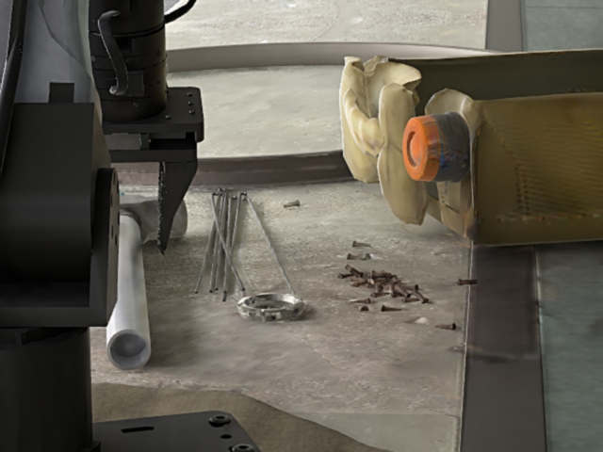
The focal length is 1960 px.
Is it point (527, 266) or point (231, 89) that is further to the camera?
point (231, 89)

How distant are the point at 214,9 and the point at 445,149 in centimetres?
128.9

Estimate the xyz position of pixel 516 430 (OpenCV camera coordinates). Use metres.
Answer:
(0.104, 0.099, 0.943)

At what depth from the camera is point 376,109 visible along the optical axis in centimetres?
138.5

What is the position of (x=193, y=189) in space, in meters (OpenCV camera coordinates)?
(-0.081, -0.027, 1.468)

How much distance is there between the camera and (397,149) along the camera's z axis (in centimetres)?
129.5

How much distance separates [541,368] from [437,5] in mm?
1438

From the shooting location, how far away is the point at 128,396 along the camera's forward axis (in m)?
0.988

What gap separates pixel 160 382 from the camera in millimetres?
1025

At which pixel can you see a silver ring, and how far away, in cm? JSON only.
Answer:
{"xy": [264, 312], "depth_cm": 112.0}

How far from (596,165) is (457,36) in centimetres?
92.9

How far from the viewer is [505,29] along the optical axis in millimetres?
2210

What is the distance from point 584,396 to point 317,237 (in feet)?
1.153

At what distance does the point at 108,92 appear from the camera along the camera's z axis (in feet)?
3.913

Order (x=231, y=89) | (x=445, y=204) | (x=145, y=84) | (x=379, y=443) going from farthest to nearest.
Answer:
(x=231, y=89) > (x=445, y=204) > (x=145, y=84) > (x=379, y=443)

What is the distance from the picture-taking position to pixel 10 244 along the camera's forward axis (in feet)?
2.602

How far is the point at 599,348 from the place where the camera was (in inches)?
42.26

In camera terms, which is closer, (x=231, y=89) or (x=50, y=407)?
(x=50, y=407)
